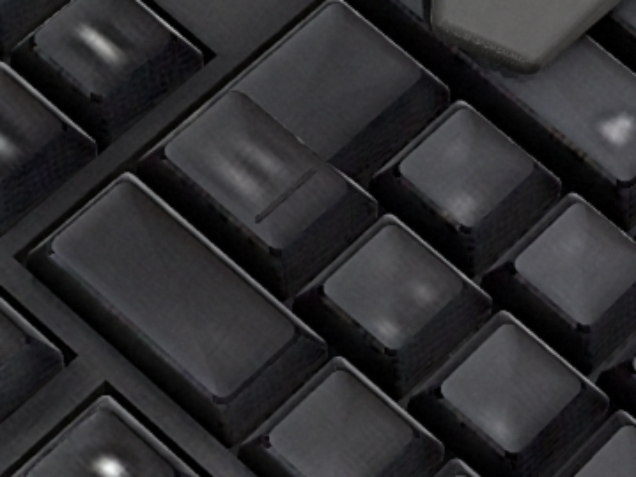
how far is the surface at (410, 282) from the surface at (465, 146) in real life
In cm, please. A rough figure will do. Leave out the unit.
2
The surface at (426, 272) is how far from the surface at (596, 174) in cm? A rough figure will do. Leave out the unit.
3
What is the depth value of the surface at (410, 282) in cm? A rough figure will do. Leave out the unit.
32
